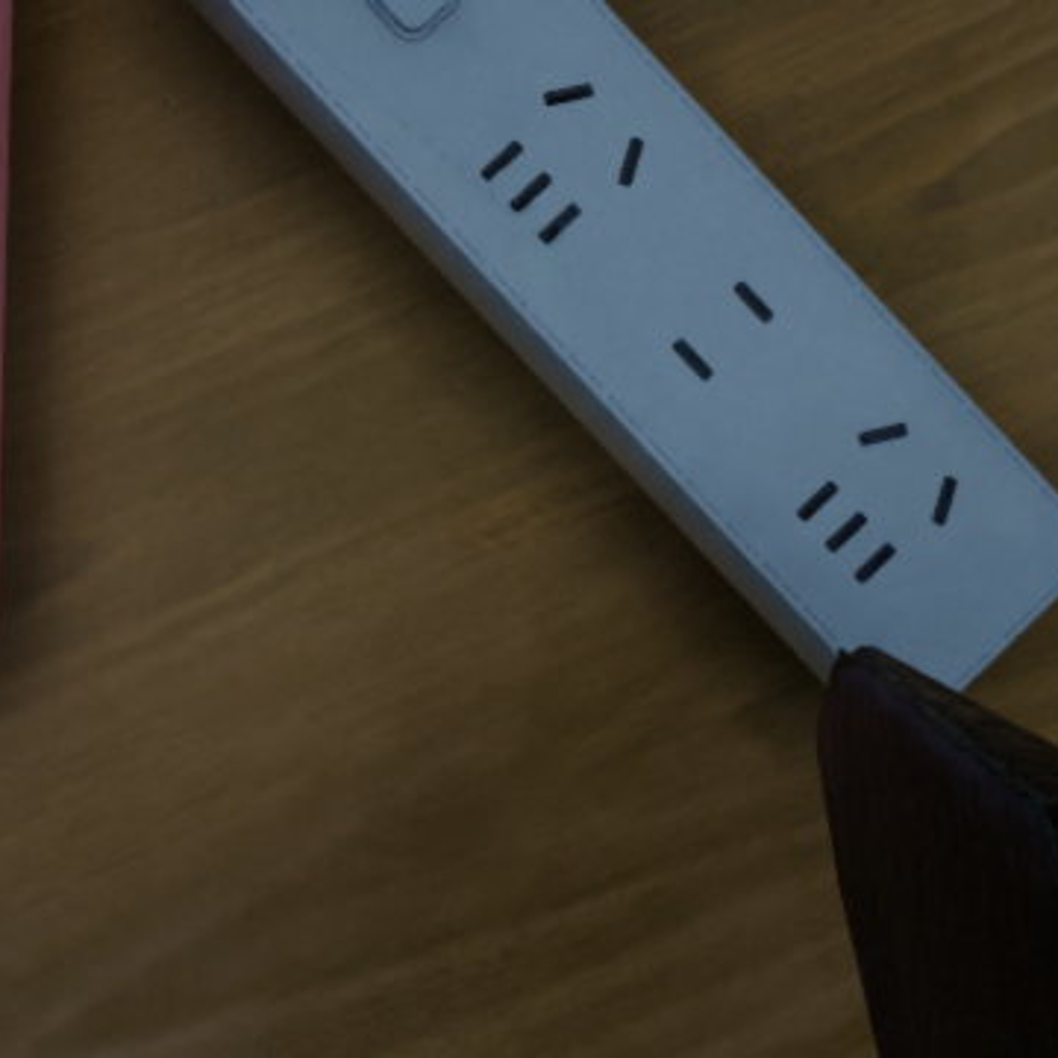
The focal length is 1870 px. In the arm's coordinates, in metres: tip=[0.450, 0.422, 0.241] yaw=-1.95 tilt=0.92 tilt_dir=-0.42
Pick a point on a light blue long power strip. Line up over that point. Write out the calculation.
Light blue long power strip: at (724, 292)
Spot straight below the gripper: (328, 589)
Error right in the image ~ 0.060 m
Error up in the image ~ 0.044 m
Image right, in the arm's axes = (cos(yaw), sin(yaw)) = (cos(-1.95), sin(-1.95)) = (-0.370, -0.929)
Image up, in the arm's axes = (-sin(yaw), cos(yaw)) = (0.929, -0.370)
Move = error right * image right + error up * image up = 0.060 * (-0.370, -0.929) + 0.044 * (0.929, -0.370) = (0.019, -0.072) m
Target = tip + move = (0.450, 0.422) + (0.019, -0.072) = (0.469, 0.350) m
Distance to move = sqrt(0.019**2 + (-0.072)**2) = 0.074 m
Lined up before the move (within 0.02 m)? 0.074 >= 0.02, so no
